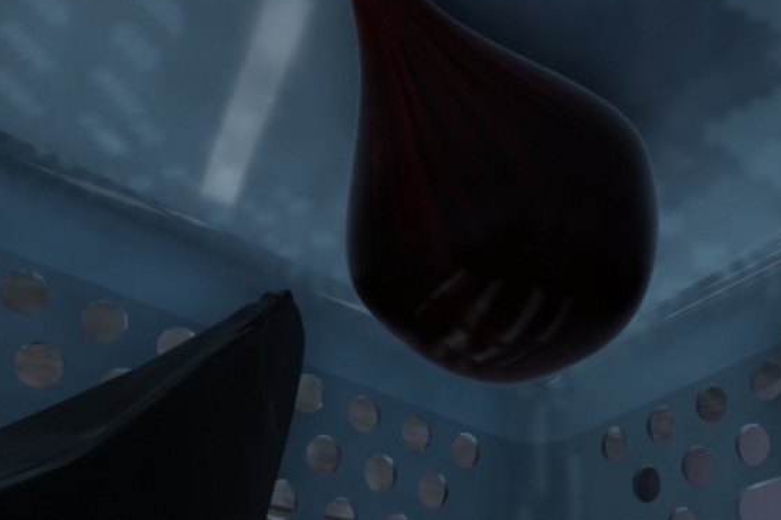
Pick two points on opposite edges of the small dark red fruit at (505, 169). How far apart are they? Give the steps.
Actual size ≈ 4.2 cm
Opposite edges: (350, 167), (653, 172)
Size in pixels = √((653 - 350)² + (172 - 167)²) = 303 px
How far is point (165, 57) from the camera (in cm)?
13.7
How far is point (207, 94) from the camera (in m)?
0.143
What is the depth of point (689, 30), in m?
0.131
